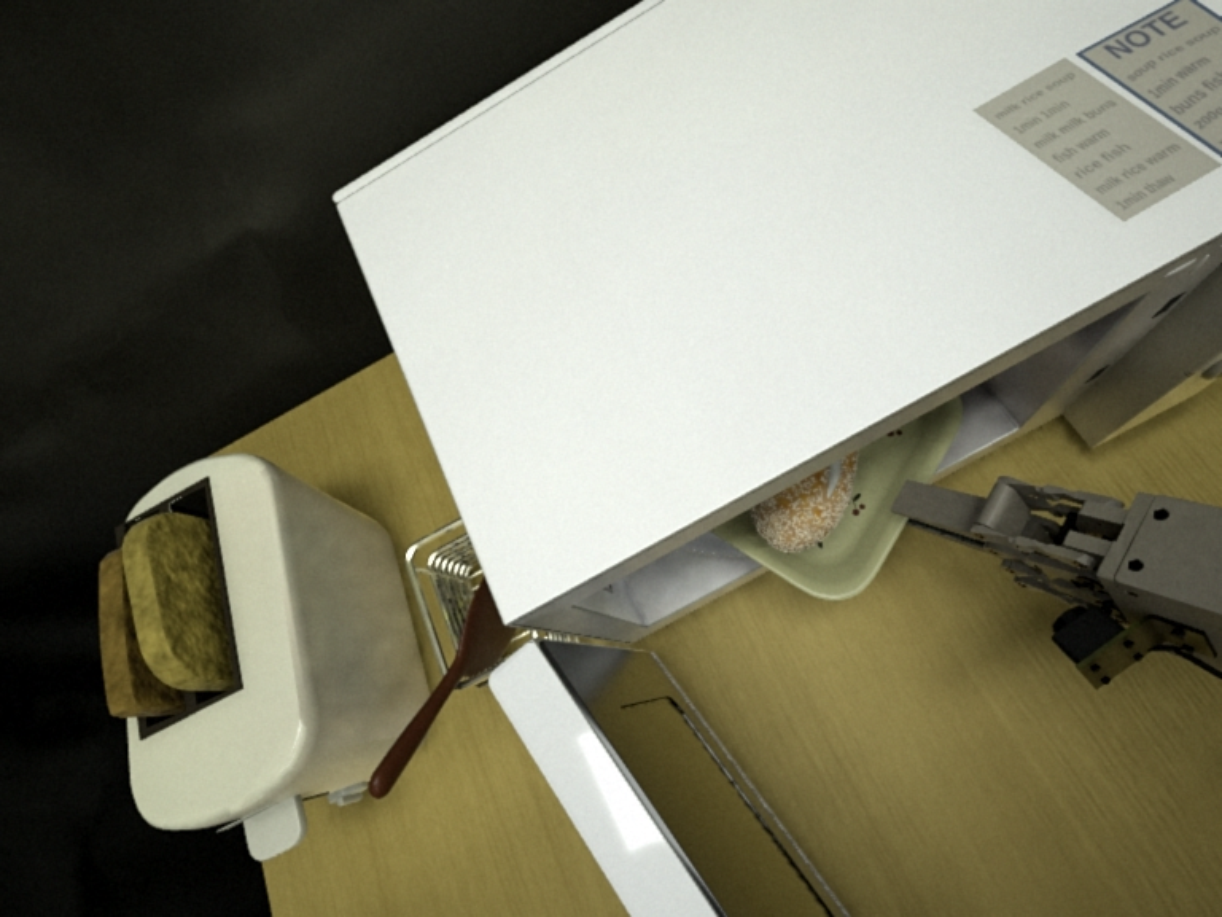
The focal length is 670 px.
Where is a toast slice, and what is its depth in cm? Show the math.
Location: (155, 545)
Edges: (162, 512), (189, 690)
Size in pixels = sqrt((189 - 162)**2 + (690 - 512)**2) = 180 px
Physical size ~ 10.8 cm
Distance from the camera = focal length * physical size / size in pixels = 670 * 10.8 / 180 = 40.2 cm
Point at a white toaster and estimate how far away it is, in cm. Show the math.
Location: (326, 702)
Edges: (262, 457), (286, 850)
Size in pixels = sqrt((286 - 262)**2 + (850 - 457)**2) = 394 px
Physical size ~ 24.2 cm
Distance from the camera = focal length * physical size / size in pixels = 670 * 24.2 / 394 = 41.2 cm
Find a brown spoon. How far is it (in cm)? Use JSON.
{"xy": [478, 651], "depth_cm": 45.2}
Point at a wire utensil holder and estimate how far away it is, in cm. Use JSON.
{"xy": [452, 602], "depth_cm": 50.6}
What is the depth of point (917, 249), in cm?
27.8
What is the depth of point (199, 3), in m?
0.36
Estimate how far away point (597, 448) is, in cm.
28.8
